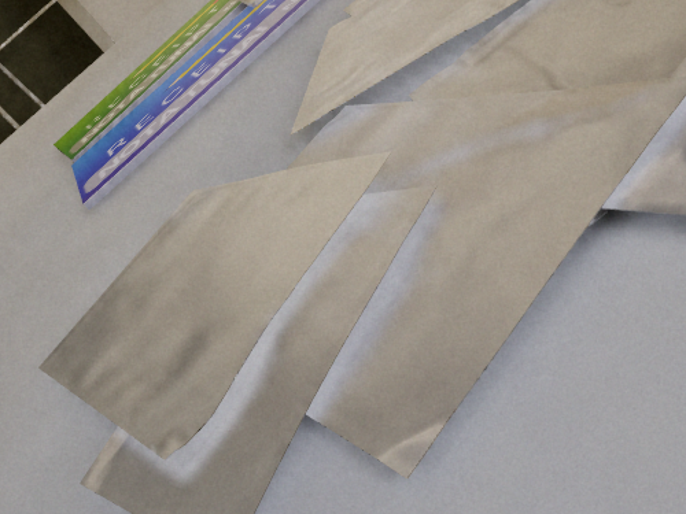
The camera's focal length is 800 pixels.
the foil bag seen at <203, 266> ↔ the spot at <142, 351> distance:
0.027 meters
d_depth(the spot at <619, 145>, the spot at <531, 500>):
0.030 meters
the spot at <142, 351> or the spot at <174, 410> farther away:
The spot at <142, 351>
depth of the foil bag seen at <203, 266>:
0.204 meters
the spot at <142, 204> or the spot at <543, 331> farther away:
The spot at <142, 204>
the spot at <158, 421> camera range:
0.158 meters
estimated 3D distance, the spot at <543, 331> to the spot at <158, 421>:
0.080 meters
